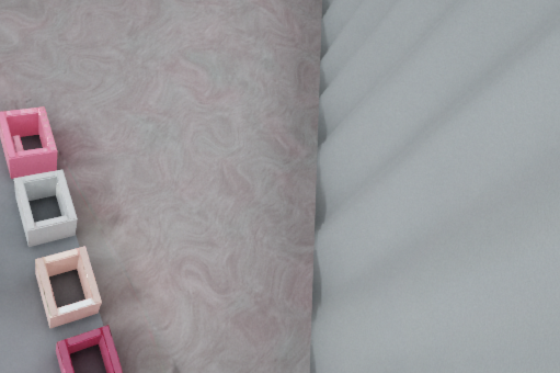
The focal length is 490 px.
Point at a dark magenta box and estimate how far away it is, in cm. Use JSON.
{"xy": [68, 372], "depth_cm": 45.3}
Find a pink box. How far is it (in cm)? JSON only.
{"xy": [11, 127], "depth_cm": 56.6}
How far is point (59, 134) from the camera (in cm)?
61.4
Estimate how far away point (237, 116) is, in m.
0.74
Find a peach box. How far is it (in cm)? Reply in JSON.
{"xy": [75, 312], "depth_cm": 48.7}
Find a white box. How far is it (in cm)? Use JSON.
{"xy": [33, 190], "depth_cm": 54.0}
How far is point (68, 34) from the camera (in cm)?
68.7
